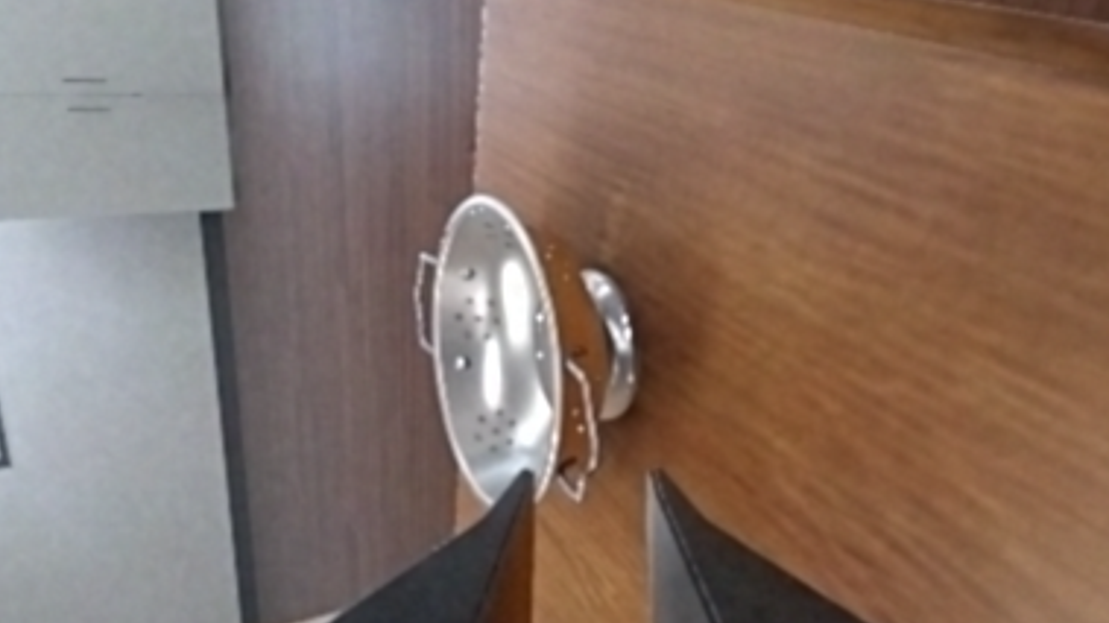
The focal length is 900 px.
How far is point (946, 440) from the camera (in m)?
0.183
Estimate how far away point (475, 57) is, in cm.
171.0
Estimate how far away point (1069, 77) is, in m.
0.151
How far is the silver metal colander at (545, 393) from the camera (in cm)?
25.5
